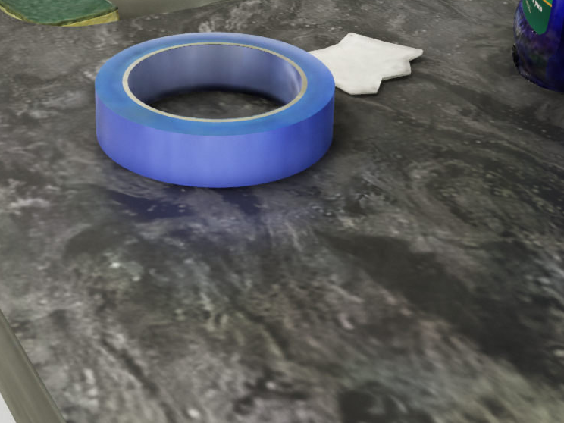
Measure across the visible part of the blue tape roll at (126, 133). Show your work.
Real span ~ 10.1 cm
Edge pixels: (95, 110), (333, 110)
Apparent span = 333 - 95 = 238 px
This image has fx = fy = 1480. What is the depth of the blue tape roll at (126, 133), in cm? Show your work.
Depth = focal length * real span / apparent span = 1480 * 10.1 / 238 = 62.8 cm
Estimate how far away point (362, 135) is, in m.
0.656
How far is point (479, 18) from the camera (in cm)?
77.5
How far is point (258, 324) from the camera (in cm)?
52.6
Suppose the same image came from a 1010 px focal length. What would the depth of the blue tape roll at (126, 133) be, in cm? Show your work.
Depth = focal length * real span / apparent span = 1010 * 10.1 / 238 = 42.9 cm
